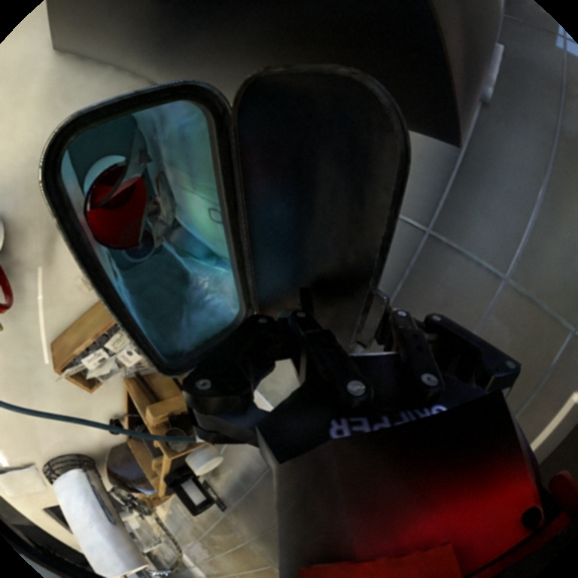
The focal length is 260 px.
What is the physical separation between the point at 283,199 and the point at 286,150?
3.0 cm

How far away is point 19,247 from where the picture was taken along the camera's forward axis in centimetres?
20.0

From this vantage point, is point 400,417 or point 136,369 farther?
point 136,369

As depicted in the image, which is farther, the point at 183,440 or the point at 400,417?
the point at 183,440

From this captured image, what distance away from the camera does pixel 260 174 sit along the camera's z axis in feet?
0.479

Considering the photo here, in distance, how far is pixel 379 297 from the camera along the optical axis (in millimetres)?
124

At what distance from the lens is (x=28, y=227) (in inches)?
7.93

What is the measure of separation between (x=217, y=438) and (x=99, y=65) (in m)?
0.372

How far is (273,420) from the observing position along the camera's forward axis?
0.071 meters

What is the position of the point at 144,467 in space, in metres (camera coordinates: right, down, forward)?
(-0.362, 0.449, 0.477)

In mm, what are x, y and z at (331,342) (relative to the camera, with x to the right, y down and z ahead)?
(16, 20, 94)

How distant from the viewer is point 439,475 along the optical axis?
29mm

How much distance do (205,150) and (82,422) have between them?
34.2 cm

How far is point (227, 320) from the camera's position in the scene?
28.1cm

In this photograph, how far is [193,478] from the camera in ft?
1.496

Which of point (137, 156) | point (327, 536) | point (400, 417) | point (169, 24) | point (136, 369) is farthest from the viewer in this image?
point (136, 369)

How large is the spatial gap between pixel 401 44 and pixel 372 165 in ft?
0.186
